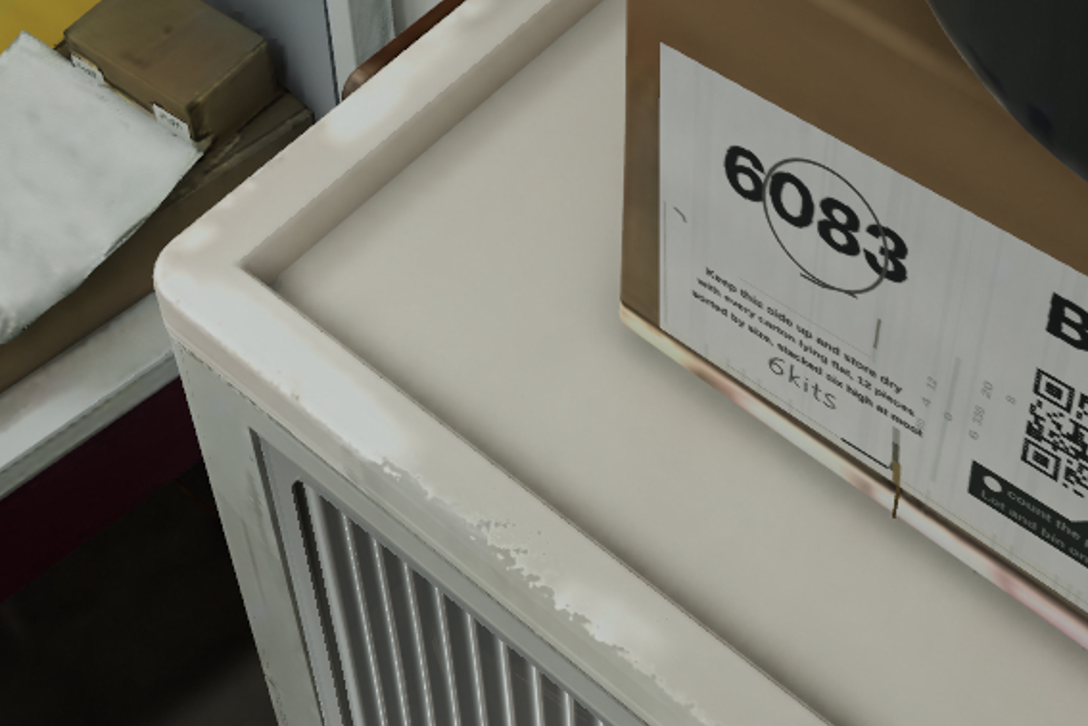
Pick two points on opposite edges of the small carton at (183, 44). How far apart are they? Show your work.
Real span ≈ 9.1 cm
Edges: (135, 107), (213, 7)
Span in pixels = √((213 − 135)² + (107 − 7)²) = 127 px
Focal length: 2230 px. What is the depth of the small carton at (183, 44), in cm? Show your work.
Depth = focal length × real span / span in pixels = 2230 × 9.1 / 127 = 159.8 cm
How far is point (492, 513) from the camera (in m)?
0.54
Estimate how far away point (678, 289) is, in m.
0.54
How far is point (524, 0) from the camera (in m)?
0.64
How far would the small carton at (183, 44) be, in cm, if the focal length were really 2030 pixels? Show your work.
Depth = focal length × real span / span in pixels = 2030 × 9.1 / 127 = 145.5 cm
